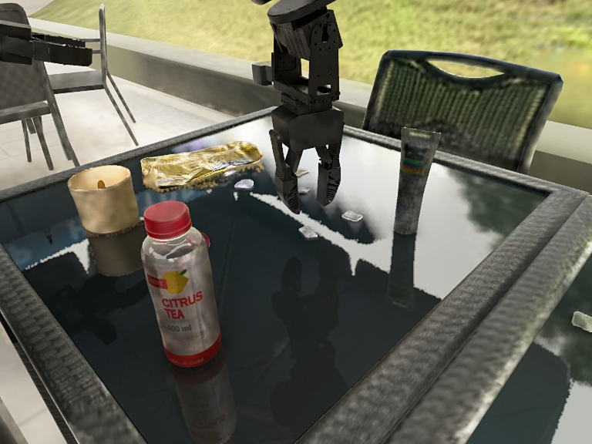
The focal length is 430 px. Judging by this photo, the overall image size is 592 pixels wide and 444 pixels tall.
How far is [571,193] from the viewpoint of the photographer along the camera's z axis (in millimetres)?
729

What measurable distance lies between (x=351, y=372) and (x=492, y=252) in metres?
0.291

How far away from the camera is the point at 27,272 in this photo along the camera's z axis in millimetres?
595

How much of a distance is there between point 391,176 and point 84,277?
0.552 meters

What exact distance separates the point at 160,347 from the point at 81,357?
83 millimetres

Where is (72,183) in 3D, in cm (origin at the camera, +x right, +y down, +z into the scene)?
(-34.6, -5.9, 66.3)

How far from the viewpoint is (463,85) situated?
1.075 meters

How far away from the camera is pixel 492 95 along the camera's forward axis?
1021mm

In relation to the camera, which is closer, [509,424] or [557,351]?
[509,424]

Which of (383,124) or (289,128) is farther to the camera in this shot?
(383,124)

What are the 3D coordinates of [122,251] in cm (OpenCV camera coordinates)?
(-25.6, 4.4, 63.2)

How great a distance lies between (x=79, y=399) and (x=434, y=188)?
2.065 feet

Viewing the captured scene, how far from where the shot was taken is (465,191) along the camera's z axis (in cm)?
76.3

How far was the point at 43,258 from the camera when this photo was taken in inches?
24.49

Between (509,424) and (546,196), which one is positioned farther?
(546,196)

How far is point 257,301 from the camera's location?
1.746ft

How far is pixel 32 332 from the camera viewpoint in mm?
493

